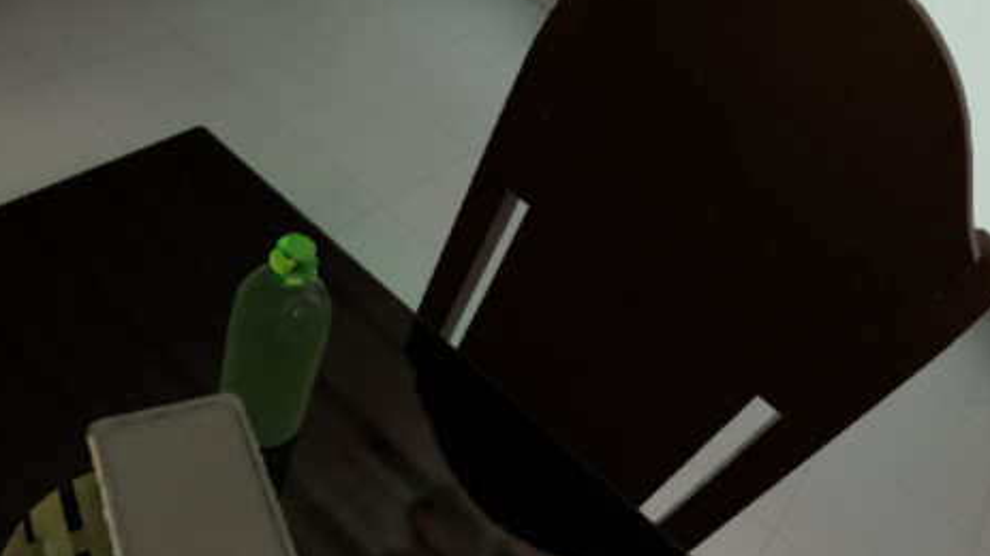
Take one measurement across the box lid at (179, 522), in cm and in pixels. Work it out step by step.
Real span ≈ 11.3 cm
Edges: (109, 539), (277, 499)
Span in the image = sqrt((277 - 109)^2 + (539 - 499)^2) = 173 px
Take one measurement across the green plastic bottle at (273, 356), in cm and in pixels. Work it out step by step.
Real span ≈ 7.4 cm
Edges: (224, 346), (318, 366)
Span in the image = sqrt((318 - 224)^2 + (366 - 346)^2) = 96 px
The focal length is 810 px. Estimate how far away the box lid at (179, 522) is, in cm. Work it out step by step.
Distance = focal length * real span / span in the image = 810 * 11.3 / 173 = 52.9 cm
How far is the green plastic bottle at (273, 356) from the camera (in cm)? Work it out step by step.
Distance = focal length * real span / span in the image = 810 * 7.4 / 96 = 62.4 cm
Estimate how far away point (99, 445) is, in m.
0.569
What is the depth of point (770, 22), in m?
0.632
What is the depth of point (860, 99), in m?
0.614
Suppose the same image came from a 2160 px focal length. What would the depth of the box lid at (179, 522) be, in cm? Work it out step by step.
Distance = focal length * real span / span in the image = 2160 * 11.3 / 173 = 141.1 cm
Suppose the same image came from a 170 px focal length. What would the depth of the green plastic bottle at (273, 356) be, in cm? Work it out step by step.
Distance = focal length * real span / span in the image = 170 * 7.4 / 96 = 13.1 cm
